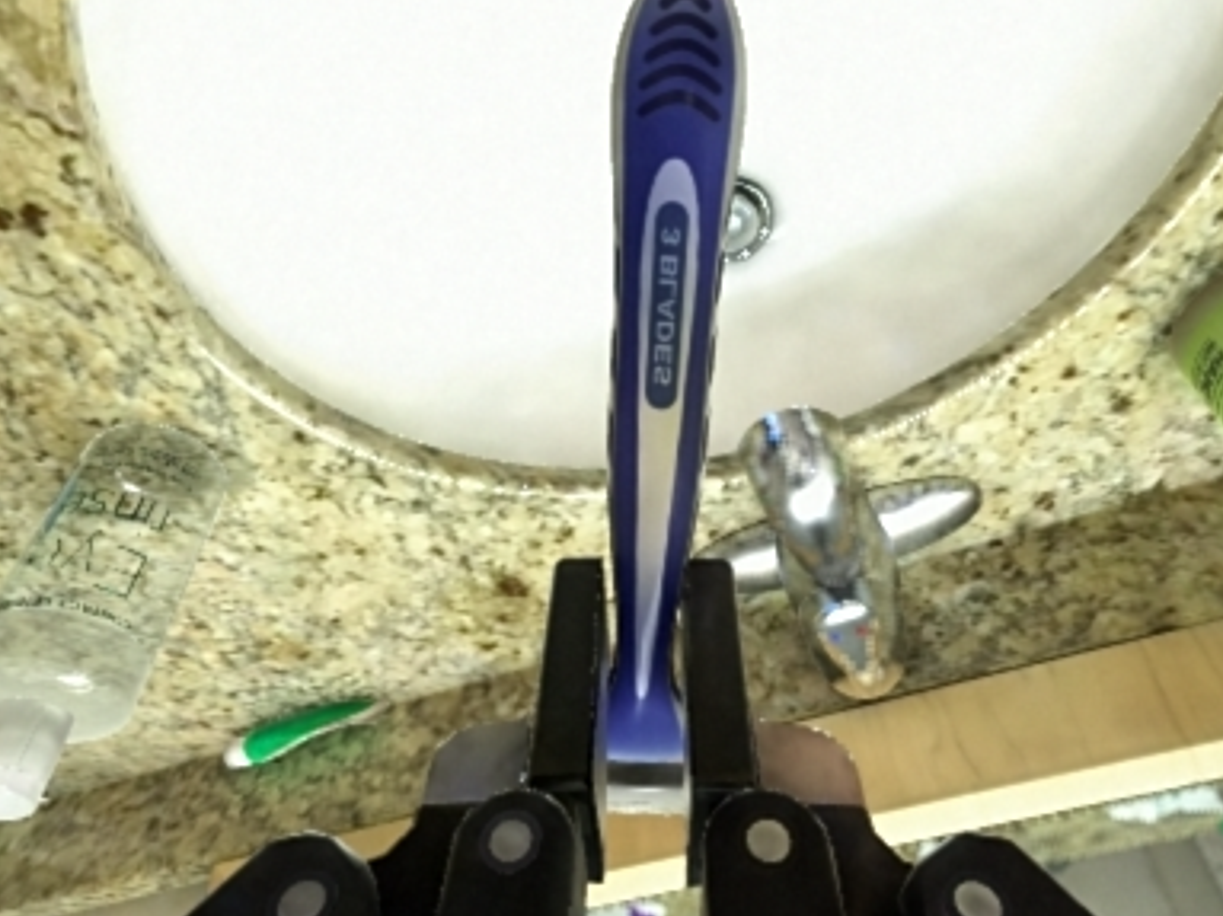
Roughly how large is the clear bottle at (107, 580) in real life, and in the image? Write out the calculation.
Actual span ≈ 12.4 cm
Edges: (37, 698), (193, 437)
Span in pixels = sqrt((193 - 37)^2 + (698 - 437)^2) = 304 px
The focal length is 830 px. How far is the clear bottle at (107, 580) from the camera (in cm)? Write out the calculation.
Distance from the camera = focal length * actual span / span in pixels = 830 * 12.4 / 304 = 33.9 cm
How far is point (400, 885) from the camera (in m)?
0.08
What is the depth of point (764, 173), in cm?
46.5
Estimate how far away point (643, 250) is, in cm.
10.4
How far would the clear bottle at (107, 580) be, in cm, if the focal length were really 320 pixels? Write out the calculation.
Distance from the camera = focal length * actual span / span in pixels = 320 * 12.4 / 304 = 13.1 cm
